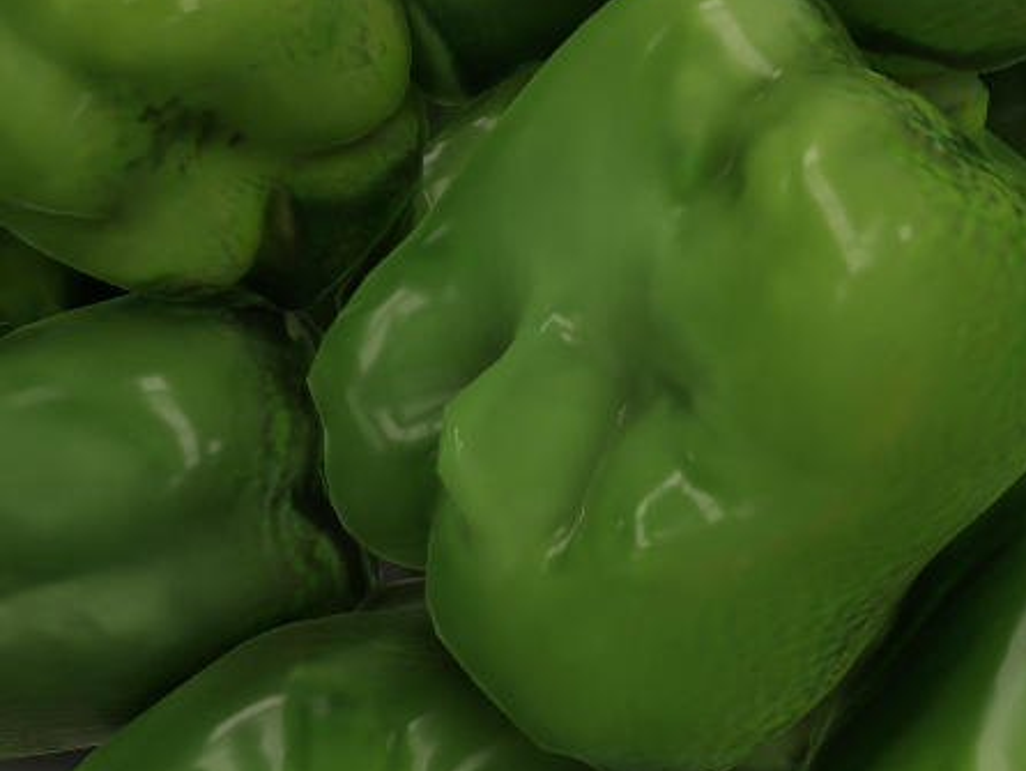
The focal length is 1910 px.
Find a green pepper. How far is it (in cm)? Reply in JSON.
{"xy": [649, 383], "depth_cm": 25.1}
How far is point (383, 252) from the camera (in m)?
0.347
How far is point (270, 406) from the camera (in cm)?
32.6
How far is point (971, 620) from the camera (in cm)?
27.6
